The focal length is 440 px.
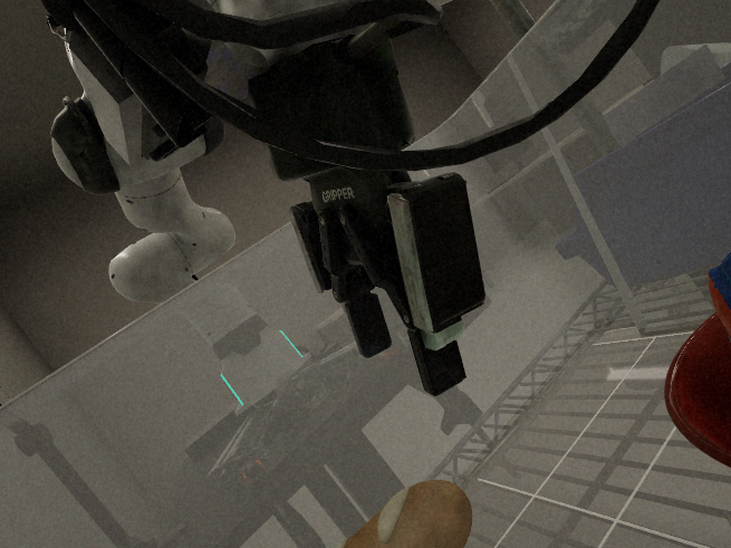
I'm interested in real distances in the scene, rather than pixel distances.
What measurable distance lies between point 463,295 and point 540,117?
0.085 meters

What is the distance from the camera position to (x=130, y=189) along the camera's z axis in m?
0.684

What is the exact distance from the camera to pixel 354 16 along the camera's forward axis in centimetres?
9.8

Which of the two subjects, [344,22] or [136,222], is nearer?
[344,22]

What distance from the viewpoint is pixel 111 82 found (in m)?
0.115

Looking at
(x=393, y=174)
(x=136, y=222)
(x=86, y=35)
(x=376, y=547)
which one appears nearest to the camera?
(x=86, y=35)

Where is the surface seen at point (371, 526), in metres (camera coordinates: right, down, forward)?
(0.004, 0.158, 0.273)

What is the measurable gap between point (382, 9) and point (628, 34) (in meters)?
0.066

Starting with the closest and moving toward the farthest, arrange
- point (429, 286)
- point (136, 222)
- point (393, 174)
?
point (429, 286) < point (393, 174) < point (136, 222)

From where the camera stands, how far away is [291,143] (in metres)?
0.106

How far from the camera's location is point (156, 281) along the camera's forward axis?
0.808 meters

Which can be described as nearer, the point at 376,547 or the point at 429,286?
the point at 429,286

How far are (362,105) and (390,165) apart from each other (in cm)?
9.0

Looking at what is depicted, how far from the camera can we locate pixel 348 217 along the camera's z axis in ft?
0.692

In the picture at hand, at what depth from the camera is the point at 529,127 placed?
11.6 centimetres

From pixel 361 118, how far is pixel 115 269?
0.757 meters

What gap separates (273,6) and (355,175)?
7.2cm

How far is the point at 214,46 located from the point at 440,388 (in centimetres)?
17.1

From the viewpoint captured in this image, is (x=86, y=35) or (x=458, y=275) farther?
(x=458, y=275)

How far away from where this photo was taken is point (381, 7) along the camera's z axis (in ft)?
0.332

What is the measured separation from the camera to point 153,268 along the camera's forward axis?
80.5 centimetres

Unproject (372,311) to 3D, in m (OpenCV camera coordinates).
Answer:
(0.004, 0.024, 0.281)

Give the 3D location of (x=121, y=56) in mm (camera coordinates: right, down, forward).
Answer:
(-56, -50, 100)
